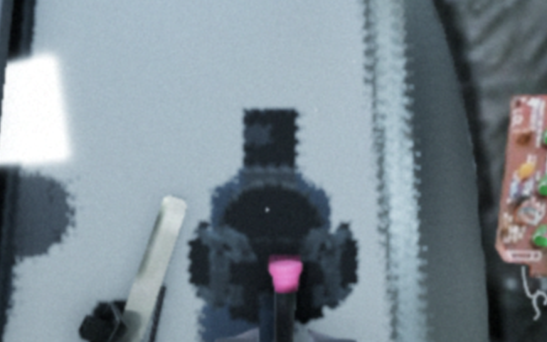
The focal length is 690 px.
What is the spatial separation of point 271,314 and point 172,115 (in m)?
0.079

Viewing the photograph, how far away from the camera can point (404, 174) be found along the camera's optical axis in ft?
0.805

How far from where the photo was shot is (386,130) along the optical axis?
24.4cm

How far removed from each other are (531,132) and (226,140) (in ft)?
0.348

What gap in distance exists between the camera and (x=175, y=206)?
0.243 meters

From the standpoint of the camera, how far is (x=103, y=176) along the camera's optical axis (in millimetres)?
243

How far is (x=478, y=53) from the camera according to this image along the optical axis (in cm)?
23.8

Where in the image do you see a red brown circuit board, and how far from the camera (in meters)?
(522, 236), 0.238 meters

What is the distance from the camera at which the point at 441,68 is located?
0.800 feet

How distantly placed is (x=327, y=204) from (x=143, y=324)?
78 millimetres

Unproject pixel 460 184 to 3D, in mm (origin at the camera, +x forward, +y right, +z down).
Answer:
(246, 67, 5)

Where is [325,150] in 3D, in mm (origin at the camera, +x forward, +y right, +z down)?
(244, 19, -7)

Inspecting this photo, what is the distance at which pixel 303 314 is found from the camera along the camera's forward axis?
0.247 m

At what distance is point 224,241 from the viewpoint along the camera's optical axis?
24.5 cm

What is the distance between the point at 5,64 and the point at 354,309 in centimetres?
14.7
